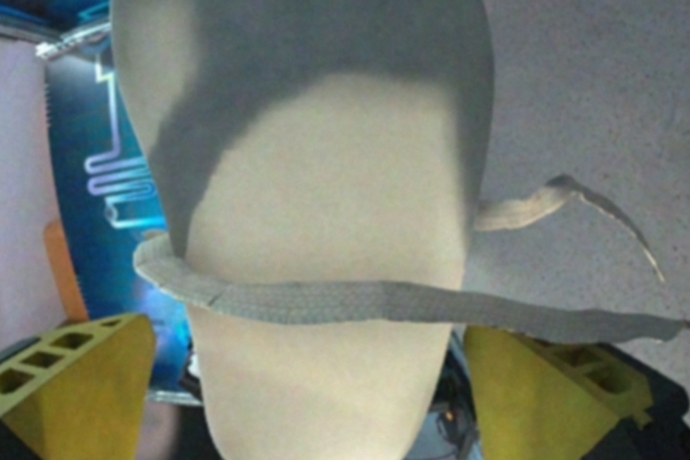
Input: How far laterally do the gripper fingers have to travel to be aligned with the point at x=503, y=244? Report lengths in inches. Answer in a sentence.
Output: Taken left-right from the claw, the point at x=503, y=244 is located 10 in to the right.
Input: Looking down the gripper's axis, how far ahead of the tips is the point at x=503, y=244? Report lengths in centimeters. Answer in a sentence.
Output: Projected onto the approach axis, the distance from the fingertips to the point at x=503, y=244 comes to 27 cm.
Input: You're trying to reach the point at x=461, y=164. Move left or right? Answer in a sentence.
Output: Relative to my fingers, the point at x=461, y=164 is on my right.
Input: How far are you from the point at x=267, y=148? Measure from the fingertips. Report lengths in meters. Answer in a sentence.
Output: The point at x=267, y=148 is located 0.05 m from the end effector's fingertips.
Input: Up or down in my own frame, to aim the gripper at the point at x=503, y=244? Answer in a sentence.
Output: In the gripper frame, the vertical direction toward the point at x=503, y=244 is down.
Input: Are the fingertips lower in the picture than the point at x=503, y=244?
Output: Yes.
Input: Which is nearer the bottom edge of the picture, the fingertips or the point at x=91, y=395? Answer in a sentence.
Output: The point at x=91, y=395 is nearer the bottom of the picture than the fingertips.
